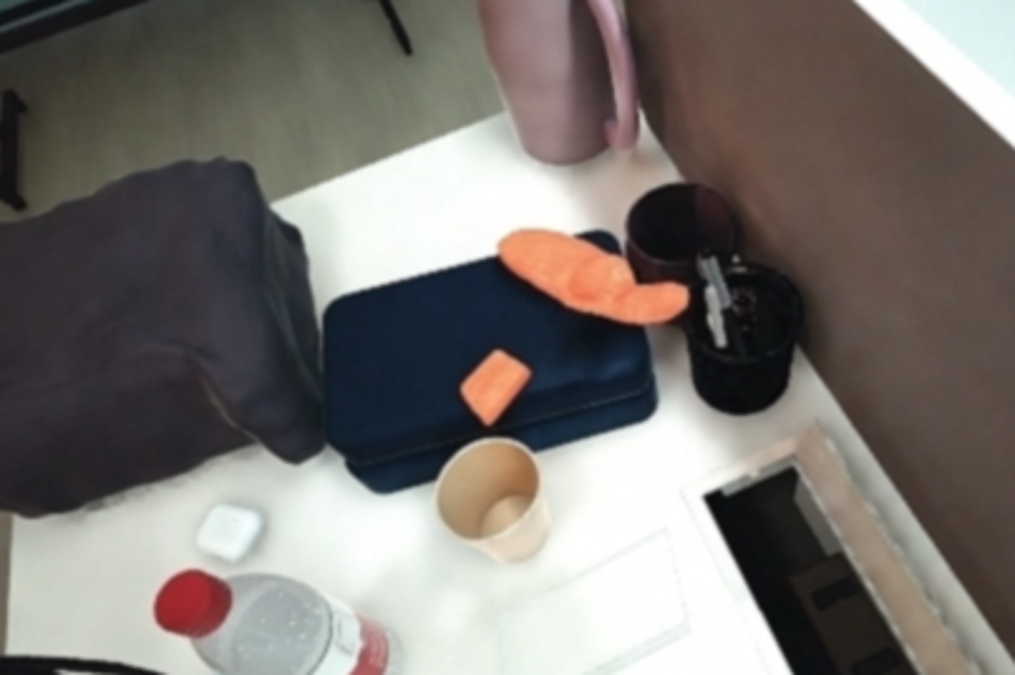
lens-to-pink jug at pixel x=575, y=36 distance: 67.4 cm
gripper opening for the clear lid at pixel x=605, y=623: 7.0 cm
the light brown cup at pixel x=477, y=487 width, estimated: 8.0 cm
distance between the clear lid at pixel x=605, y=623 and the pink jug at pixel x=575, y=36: 49.9 cm
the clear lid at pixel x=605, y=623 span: 14.3 cm
